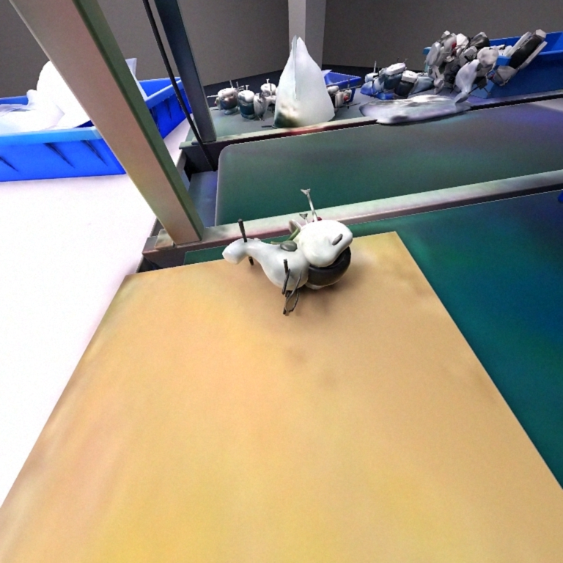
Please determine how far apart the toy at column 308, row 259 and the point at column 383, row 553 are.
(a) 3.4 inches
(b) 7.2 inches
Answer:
(b)
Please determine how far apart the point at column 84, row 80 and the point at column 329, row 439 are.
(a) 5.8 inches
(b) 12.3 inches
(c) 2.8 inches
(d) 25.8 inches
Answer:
(b)
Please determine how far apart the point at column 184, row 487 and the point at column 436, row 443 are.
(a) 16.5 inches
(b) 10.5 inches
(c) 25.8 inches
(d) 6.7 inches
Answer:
(d)
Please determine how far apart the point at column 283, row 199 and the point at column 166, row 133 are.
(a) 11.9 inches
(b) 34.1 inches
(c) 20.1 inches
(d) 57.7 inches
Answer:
(c)
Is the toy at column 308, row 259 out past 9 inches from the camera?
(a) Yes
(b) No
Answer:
(b)
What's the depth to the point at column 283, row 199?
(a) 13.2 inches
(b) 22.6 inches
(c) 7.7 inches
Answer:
(a)
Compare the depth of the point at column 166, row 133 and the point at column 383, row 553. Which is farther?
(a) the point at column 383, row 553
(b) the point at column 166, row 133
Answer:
(b)
